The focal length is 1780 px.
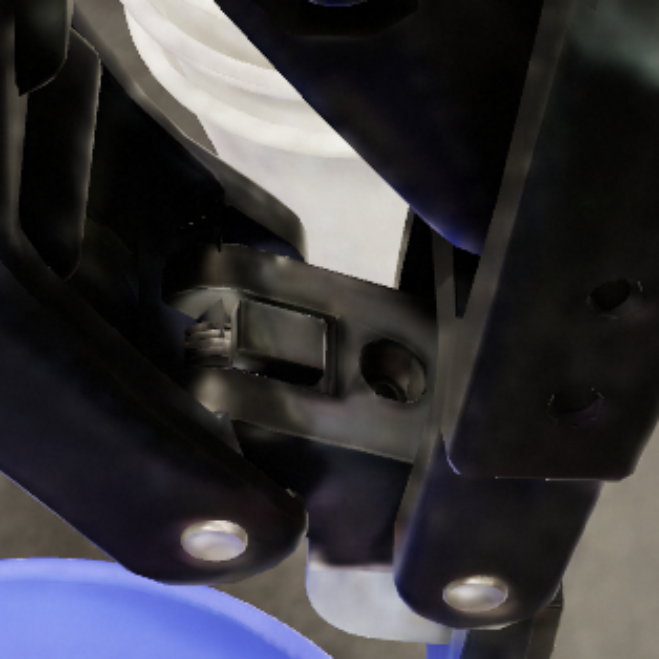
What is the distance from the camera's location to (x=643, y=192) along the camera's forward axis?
0.272 ft

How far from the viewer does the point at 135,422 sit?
0.350 feet

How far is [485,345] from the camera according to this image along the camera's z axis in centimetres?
9.4

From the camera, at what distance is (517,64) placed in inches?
3.39

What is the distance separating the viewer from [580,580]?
0.287m

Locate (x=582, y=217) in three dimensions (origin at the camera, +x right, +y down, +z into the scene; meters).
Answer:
(0.012, -0.005, 0.085)

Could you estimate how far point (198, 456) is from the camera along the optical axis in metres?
0.110

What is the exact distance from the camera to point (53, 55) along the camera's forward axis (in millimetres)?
92

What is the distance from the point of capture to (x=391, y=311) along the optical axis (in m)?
0.127

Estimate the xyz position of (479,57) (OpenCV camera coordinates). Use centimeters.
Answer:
(0.7, -1.3, 8.6)

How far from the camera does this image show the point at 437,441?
108mm

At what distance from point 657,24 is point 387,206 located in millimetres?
167

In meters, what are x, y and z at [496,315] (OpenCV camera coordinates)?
(0.008, -0.001, 0.092)
